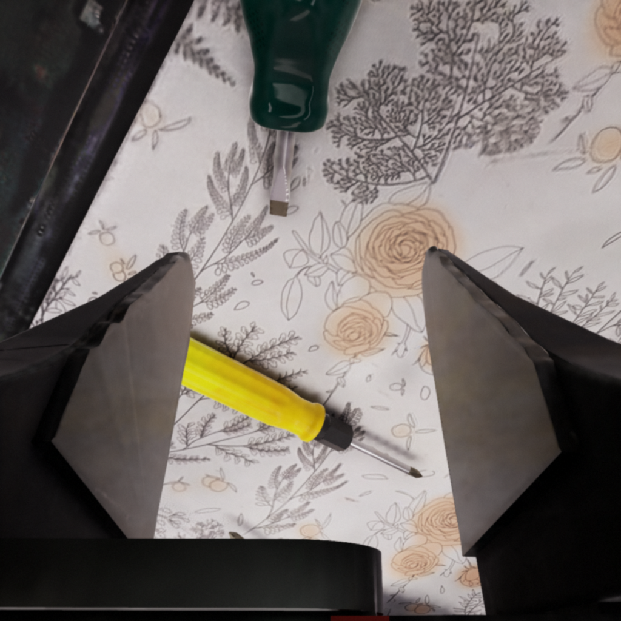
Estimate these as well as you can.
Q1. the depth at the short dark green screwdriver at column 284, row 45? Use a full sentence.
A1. The range from the camera to the short dark green screwdriver at column 284, row 45 is 16.6 cm.

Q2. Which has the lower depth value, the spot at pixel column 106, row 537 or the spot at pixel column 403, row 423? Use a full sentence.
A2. Between the spot at pixel column 106, row 537 and the spot at pixel column 403, row 423, the one more in the foreground is the spot at pixel column 106, row 537.

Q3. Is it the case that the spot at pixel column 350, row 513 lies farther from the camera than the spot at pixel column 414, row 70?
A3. Yes

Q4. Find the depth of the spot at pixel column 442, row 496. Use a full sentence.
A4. Seen from the camera, the spot at pixel column 442, row 496 lies at a depth of 32.2 cm.

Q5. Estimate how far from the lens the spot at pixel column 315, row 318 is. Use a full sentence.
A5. The spot at pixel column 315, row 318 has a depth from the camera of 25.6 cm.

